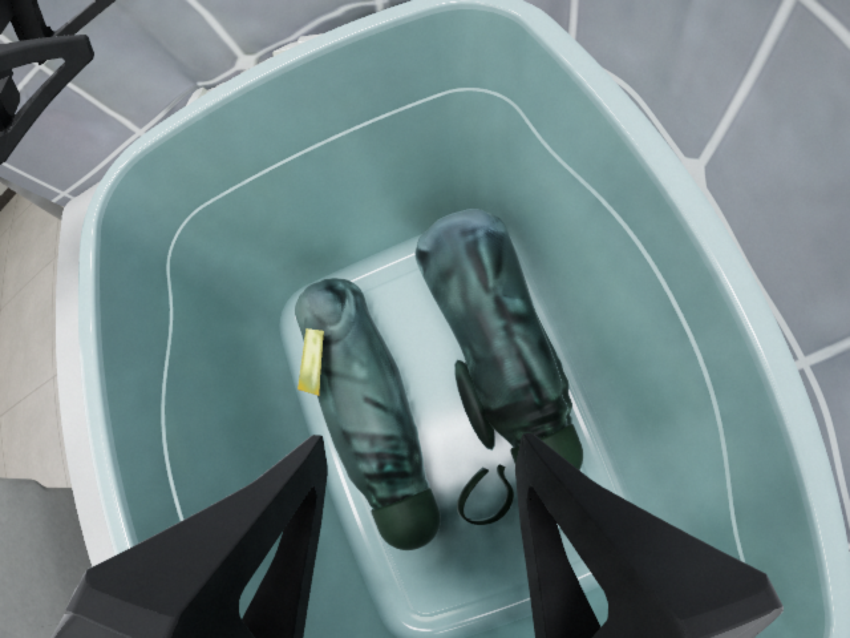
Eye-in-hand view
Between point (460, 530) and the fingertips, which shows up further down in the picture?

Point (460, 530)

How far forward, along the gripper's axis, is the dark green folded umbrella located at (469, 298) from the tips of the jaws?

13.5 cm

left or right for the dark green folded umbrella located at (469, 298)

Right

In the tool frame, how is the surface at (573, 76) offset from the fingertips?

5.3 cm to the right, 10.5 cm up, 6.3 cm forward

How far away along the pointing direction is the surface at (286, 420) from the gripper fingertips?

10.9 cm

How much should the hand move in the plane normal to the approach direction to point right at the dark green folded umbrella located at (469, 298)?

2.6 cm to the right, 1.0 cm down

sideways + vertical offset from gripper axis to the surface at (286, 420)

8.5 cm to the left, 8.0 cm down

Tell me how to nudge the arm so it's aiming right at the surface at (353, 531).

4.6 cm to the left, 15.4 cm down

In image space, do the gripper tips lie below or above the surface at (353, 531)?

Above

